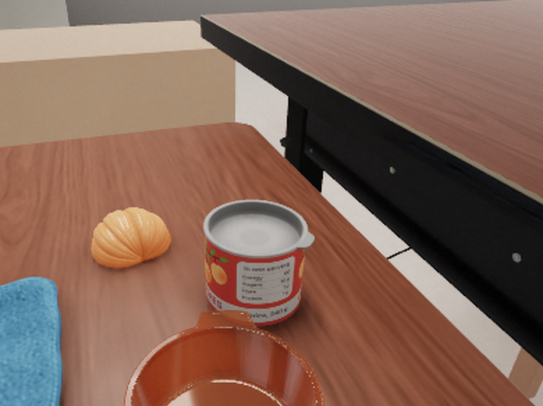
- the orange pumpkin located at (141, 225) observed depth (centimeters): 34.2
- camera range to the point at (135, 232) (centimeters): 33.9
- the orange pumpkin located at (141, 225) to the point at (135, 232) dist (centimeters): 0.7
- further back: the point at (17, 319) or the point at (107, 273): point at (107, 273)
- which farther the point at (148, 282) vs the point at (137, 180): point at (137, 180)
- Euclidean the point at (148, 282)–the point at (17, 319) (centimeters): 8.7
